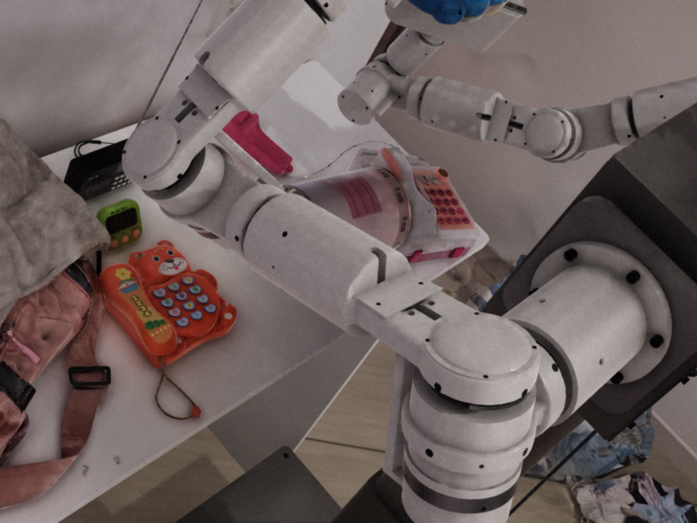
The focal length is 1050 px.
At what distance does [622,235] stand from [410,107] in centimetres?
64.7

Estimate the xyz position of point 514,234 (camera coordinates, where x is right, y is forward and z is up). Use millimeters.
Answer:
(475, 3014, 77)

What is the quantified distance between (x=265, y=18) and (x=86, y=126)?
69.4 centimetres

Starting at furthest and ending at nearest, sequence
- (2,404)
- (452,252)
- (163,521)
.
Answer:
1. (163,521)
2. (452,252)
3. (2,404)

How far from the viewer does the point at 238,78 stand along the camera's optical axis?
85.4 centimetres

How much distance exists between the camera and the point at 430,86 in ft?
4.744

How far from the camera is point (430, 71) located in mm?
2993

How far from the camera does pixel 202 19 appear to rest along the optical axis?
1.478 m

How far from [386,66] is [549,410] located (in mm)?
829

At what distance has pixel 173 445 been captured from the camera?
1.258m

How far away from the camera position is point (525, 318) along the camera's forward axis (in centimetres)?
80.7

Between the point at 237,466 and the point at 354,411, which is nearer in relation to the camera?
the point at 237,466

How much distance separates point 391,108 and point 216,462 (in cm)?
127.3

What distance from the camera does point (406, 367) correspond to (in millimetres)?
778

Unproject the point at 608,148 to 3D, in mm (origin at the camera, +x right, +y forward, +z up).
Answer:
(670, 2713, 293)

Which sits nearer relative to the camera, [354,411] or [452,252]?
[452,252]

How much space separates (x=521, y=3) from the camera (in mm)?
1388
